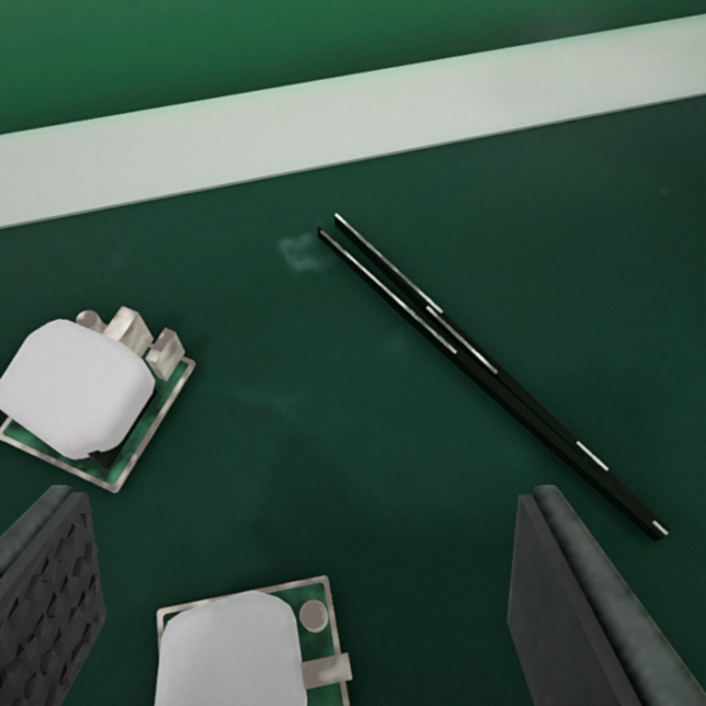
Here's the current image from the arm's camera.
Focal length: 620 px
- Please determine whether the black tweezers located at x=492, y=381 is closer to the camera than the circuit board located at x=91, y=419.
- no
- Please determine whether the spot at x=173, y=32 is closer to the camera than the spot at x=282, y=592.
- no
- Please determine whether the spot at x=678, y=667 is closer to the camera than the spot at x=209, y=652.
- yes
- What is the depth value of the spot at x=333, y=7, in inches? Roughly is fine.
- approximately 10 inches
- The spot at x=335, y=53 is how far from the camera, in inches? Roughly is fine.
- approximately 10 inches
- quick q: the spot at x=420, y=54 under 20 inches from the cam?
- yes
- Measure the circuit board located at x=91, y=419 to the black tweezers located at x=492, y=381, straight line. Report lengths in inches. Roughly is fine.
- approximately 4 inches
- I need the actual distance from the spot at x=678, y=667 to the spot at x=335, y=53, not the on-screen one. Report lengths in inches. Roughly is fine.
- approximately 9 inches
